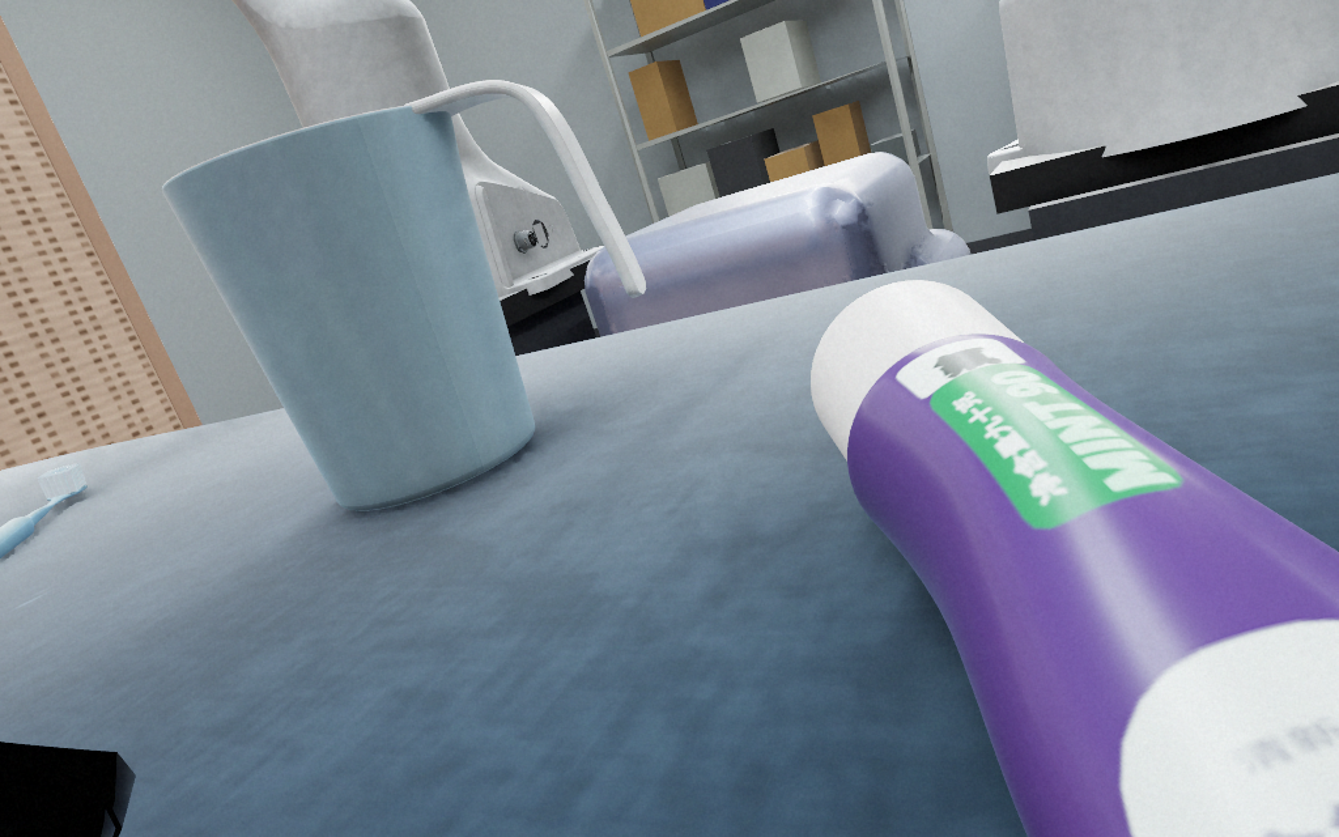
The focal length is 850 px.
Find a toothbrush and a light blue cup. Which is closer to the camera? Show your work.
Toothbrush: at (64, 487), depth: about 43.5 cm
Light blue cup: at (409, 283), depth: about 22.7 cm
Comparison: 22.7 < 43.5
Closer to the camera: light blue cup
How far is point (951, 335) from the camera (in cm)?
11.6
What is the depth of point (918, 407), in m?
0.100
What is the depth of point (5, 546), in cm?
35.9
